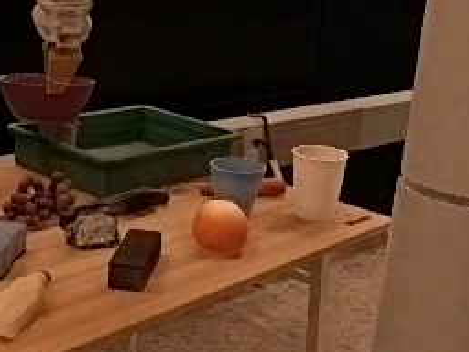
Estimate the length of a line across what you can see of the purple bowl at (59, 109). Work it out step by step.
Physical span ≈ 13.0 cm
Edges: (3, 97), (85, 103)
Span in the image = sqrt((85 - 3)^2 + (103 - 97)^2) = 82 px
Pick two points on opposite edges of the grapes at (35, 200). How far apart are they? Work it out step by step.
Physical span ≈ 11.0 cm
Edges: (1, 205), (73, 195)
Span in the image = sqrt((73 - 1)^2 + (205 - 195)^2) = 73 px
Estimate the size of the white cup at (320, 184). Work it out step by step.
Physical span ≈ 12.6 cm
Edges: (320, 144), (320, 221)
Span in the image = 221 - 144 = 77 px
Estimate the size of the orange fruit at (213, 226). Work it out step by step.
Physical span ≈ 7.8 cm
Edges: (192, 226), (249, 226)
Span in the image = 249 - 192 = 57 px
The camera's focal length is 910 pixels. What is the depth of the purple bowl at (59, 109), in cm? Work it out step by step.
Depth = focal length * physical span / span in the image = 910 * 13.0 / 82 = 144.3 cm
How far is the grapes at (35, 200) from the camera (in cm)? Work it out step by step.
Depth = focal length * physical span / span in the image = 910 * 11.0 / 73 = 137.1 cm
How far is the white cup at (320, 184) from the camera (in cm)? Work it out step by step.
Depth = focal length * physical span / span in the image = 910 * 12.6 / 77 = 148.9 cm
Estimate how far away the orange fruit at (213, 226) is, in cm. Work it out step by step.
Depth = focal length * physical span / span in the image = 910 * 7.8 / 57 = 124.5 cm
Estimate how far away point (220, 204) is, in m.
1.257
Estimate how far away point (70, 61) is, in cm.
136.4
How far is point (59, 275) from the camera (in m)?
1.148
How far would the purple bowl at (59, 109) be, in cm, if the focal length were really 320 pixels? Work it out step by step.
Depth = focal length * physical span / span in the image = 320 * 13.0 / 82 = 50.7 cm
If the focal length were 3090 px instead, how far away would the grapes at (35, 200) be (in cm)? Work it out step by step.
Depth = focal length * physical span / span in the image = 3090 * 11.0 / 73 = 465.6 cm
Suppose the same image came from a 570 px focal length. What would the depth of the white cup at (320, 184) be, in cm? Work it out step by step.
Depth = focal length * physical span / span in the image = 570 * 12.6 / 77 = 93.3 cm
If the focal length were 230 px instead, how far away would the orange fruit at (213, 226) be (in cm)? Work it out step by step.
Depth = focal length * physical span / span in the image = 230 * 7.8 / 57 = 31.5 cm
